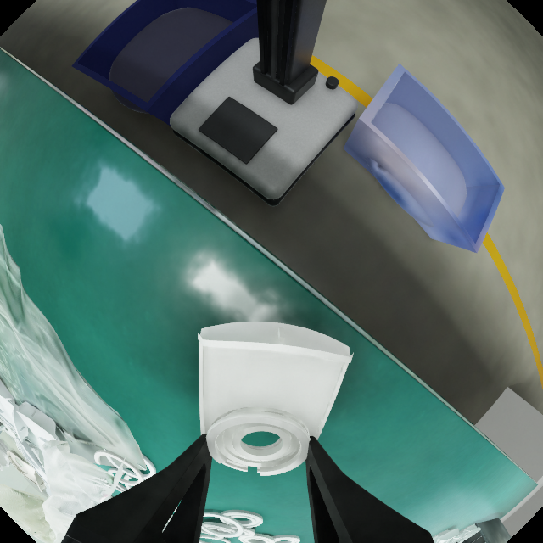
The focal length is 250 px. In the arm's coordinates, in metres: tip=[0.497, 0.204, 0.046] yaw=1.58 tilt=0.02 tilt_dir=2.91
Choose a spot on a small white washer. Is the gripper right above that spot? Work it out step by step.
Small white washer: at (254, 516)
Going straight down, the gripper lands at: (260, 409)
Gap right in the picture ≈ -0.010 m
Gap up in the picture ≈ -0.146 m
Picture right, in the arm's axes = (cos(yaw), sin(yaw)) = (cos(1.58), sin(1.58)) = (-0.009, 1.000)
Picture up, in the arm's axes = (-sin(yaw), cos(yaw)) = (-1.000, -0.009)
Move = gap right × picture right + gap up × picture up = -0.010 × (-0.009, 1.000) + (-0.146) × (-1.000, -0.009) = (0.146, -0.009) m
Goal = tip + move = (0.497, 0.204) + (0.146, -0.009) = (0.643, 0.195) m
Distance to move = √(0.146² + (-0.009)²) = 0.146 m
Lined up (within 0.02 m)? 0.146 ≥ 0.02, so no
